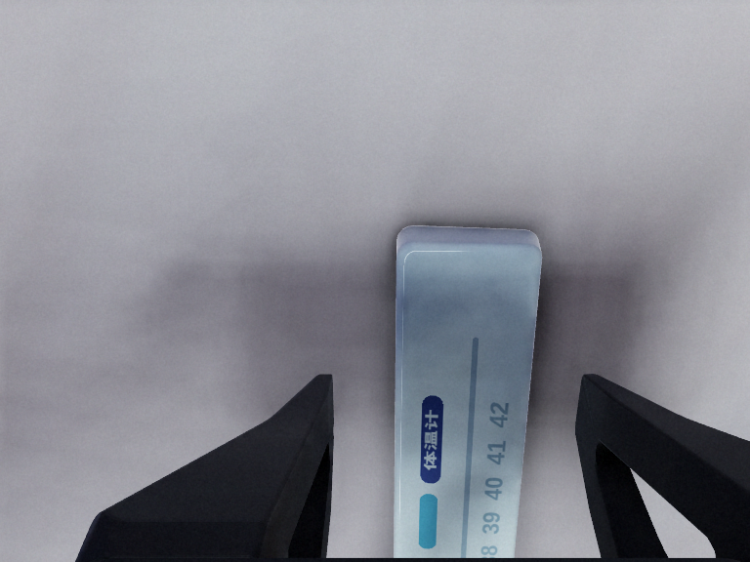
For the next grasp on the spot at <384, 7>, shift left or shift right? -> Confirmed: left.
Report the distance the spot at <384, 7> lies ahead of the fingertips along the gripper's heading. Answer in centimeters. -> Looks like 2.2 cm.
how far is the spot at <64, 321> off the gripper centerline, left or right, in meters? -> Something like 0.084 m to the left.
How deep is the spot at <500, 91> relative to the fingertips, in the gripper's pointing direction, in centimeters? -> 2.2 cm or so.
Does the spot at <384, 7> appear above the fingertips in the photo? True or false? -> True.
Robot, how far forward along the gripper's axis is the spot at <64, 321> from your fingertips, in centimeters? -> Estimated 2.3 cm.
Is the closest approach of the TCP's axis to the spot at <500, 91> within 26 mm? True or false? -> false
